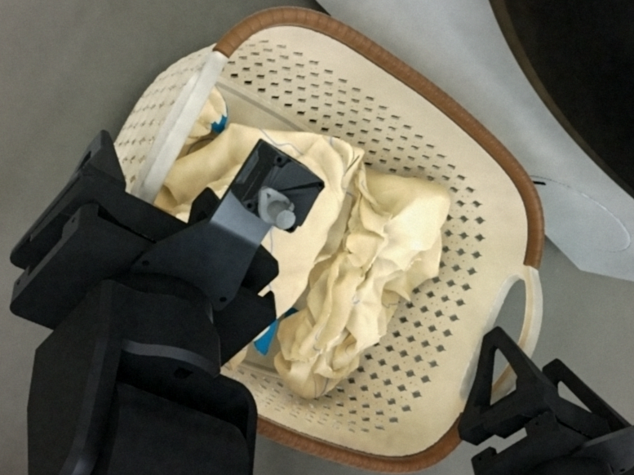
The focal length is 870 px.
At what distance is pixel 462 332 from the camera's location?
0.634m

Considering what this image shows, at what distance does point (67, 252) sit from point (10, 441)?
0.278 meters

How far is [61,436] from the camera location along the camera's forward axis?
1.006 feet

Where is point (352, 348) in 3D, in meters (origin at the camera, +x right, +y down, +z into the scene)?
(0.025, 0.077, 0.606)

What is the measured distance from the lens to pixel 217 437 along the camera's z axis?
327 mm

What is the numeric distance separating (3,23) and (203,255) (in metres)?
0.280

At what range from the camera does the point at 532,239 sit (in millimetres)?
613

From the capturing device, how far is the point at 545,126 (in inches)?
23.73

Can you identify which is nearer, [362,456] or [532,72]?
[532,72]

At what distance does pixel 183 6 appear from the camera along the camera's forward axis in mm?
614

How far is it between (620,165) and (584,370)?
0.448m

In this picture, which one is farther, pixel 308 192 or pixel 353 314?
pixel 353 314

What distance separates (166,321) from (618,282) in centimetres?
67.6

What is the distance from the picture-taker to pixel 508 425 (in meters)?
0.530

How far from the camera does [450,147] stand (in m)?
0.603

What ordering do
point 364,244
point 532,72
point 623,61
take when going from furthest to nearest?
1. point 364,244
2. point 532,72
3. point 623,61

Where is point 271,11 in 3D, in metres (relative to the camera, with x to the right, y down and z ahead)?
(-0.025, -0.124, 0.478)

